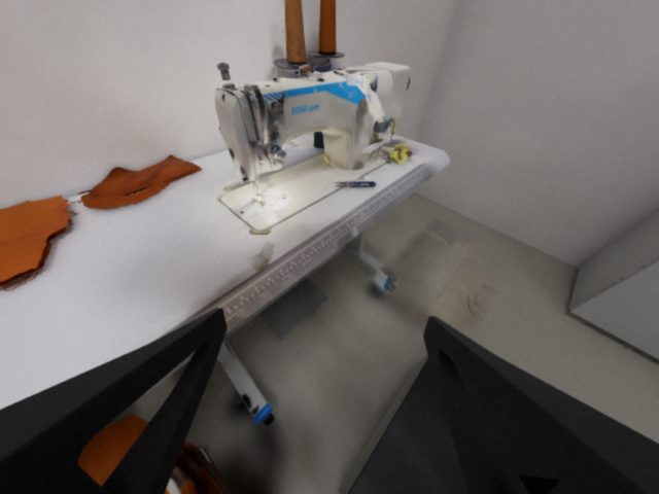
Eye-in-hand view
the orange thread cone at x=324, y=27 distance to camera = 64.5 centimeters
line length the point at x=510, y=24 to the orange fabric at x=172, y=166 = 164.3 centimeters
the point at x=270, y=418 to the orange thread cone at x=324, y=27 straight line = 127.7 centimeters
the orange fabric at x=172, y=166 camera distance = 57.9 centimeters
the point at x=510, y=24 camera range = 106.6 centimeters
